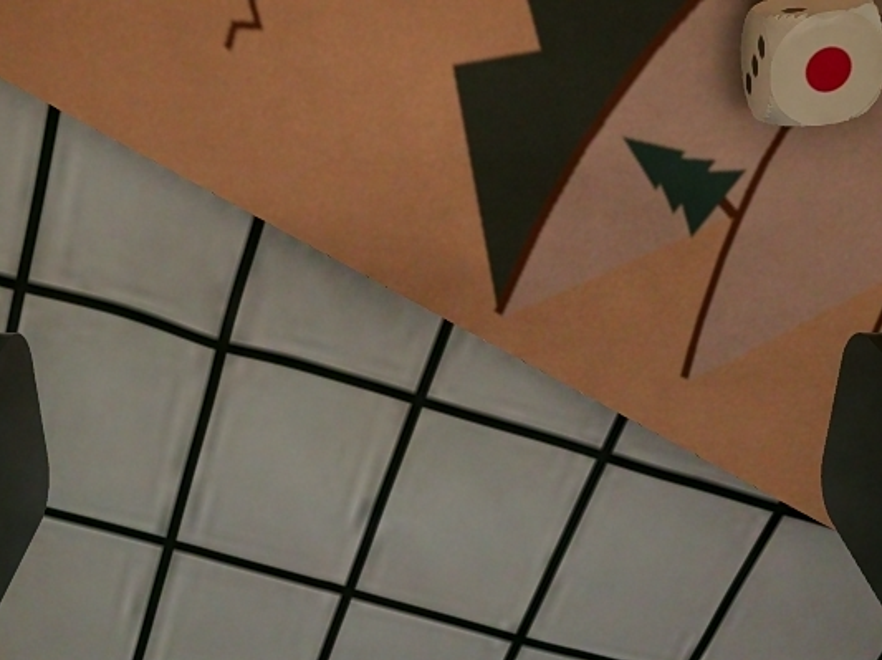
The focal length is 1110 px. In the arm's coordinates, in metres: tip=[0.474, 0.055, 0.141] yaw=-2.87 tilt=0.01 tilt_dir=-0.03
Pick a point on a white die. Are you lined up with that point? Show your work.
White die: pixel (834, 78)
Going straight down, the gripper lands at: (425, 185)
Offset right in the image ~ 0.059 m
Offset up in the image ~ 0.023 m
Image right, in the arm's axes = (cos(yaw), sin(yaw)) = (cos(-2.87), sin(-2.87)) = (-0.963, -0.268)
Image up, in the arm's axes = (-sin(yaw), cos(yaw)) = (0.268, -0.963)
Move = offset right * image right + offset up * image up = 0.059 * (-0.963, -0.268) + 0.023 * (0.268, -0.963) = (-0.051, -0.038) m
New position = tip + move = (0.474, 0.055) + (-0.051, -0.038) = (0.423, 0.017) m
Distance to move = sqrt((-0.051)**2 + (-0.038)**2) = 0.064 m
Lined up (within 0.02 m)? 0.064 >= 0.02, so no
